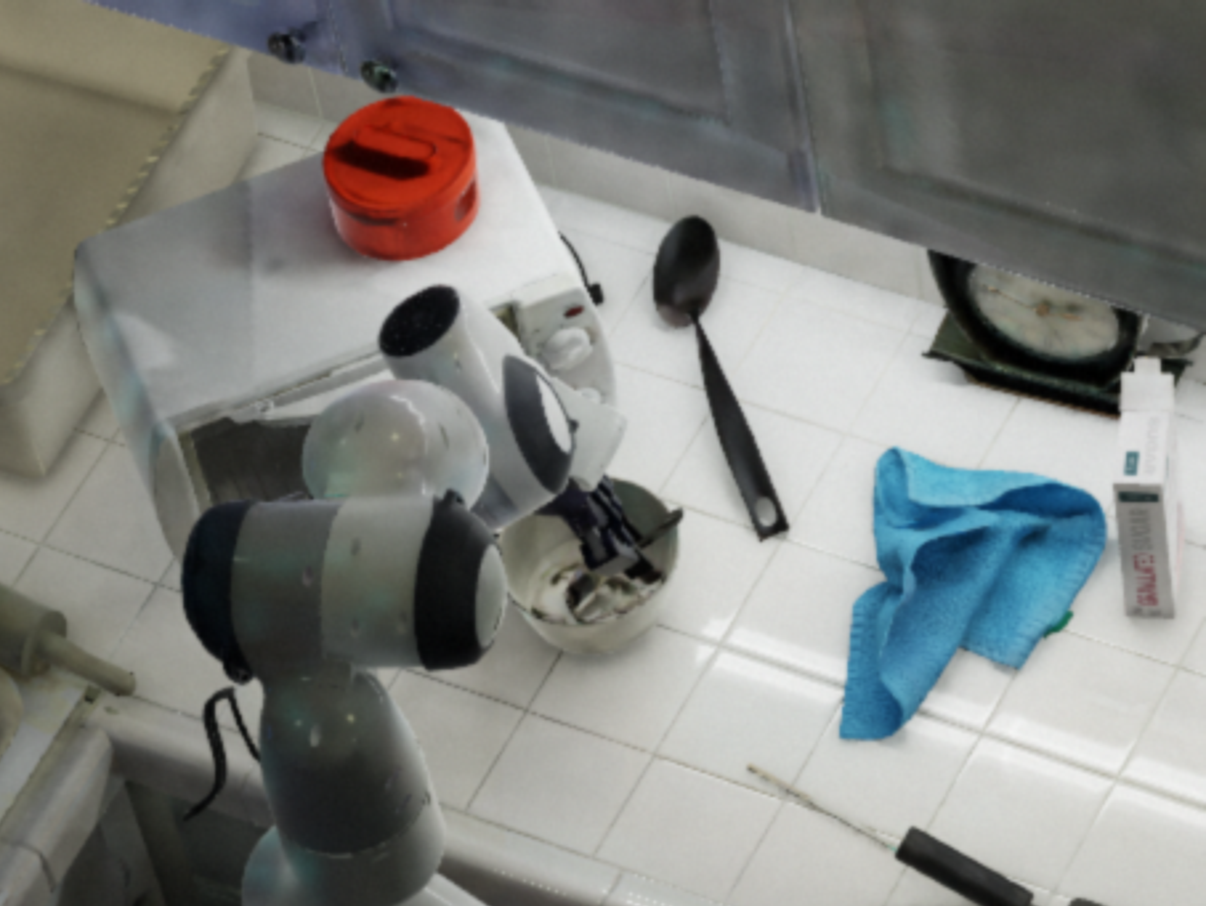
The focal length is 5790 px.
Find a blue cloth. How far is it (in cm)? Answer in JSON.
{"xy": [1010, 580], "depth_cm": 444.5}
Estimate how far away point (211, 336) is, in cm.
448.6
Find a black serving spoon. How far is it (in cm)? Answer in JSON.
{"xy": [694, 282], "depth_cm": 468.1}
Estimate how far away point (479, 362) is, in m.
4.200
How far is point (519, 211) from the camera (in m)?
4.500
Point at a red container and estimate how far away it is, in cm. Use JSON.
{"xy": [378, 179], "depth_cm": 447.0}
